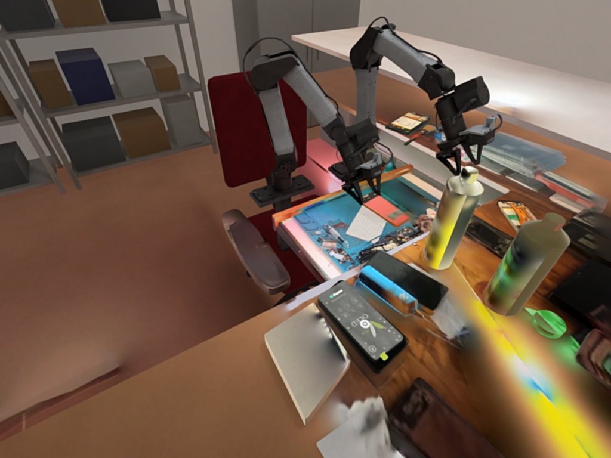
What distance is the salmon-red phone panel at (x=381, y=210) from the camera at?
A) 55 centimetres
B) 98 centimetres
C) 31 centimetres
B
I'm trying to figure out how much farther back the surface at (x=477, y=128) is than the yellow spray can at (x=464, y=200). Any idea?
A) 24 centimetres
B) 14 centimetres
A
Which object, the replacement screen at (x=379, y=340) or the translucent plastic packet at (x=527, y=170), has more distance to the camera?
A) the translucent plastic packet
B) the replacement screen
A
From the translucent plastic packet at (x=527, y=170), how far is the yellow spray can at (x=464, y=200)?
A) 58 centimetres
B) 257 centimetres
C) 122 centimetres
A
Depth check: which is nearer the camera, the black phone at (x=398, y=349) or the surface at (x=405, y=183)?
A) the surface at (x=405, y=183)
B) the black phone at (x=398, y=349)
B
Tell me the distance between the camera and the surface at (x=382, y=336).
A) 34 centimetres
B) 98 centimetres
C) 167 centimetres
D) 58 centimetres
D
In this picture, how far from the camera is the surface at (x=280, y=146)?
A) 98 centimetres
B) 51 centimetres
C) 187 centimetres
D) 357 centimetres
A
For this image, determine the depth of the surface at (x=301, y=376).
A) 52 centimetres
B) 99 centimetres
A
